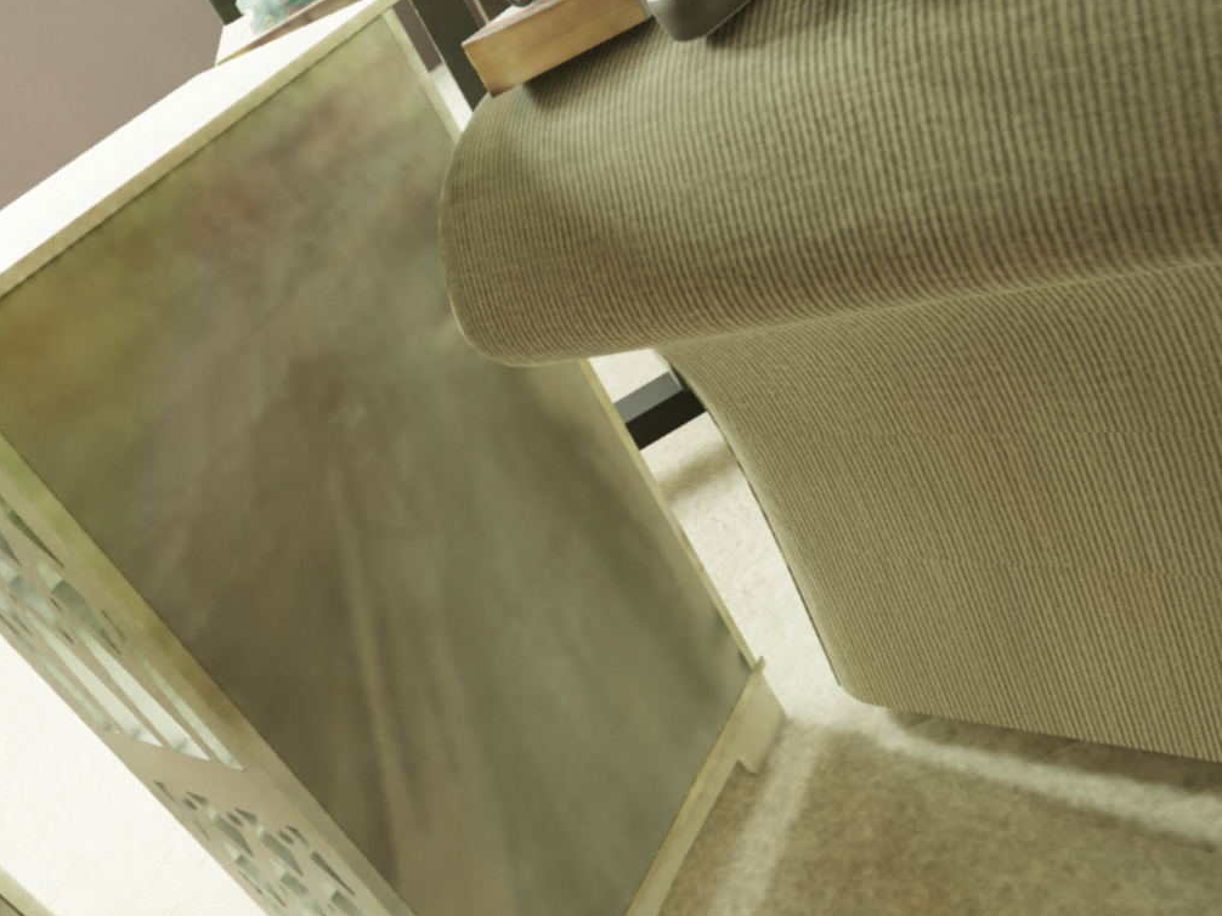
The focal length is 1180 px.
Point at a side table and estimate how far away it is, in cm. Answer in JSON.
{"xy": [329, 496], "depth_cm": 74.0}
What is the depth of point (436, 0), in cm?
227.2
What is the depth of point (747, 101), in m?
0.555
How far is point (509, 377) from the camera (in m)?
0.862
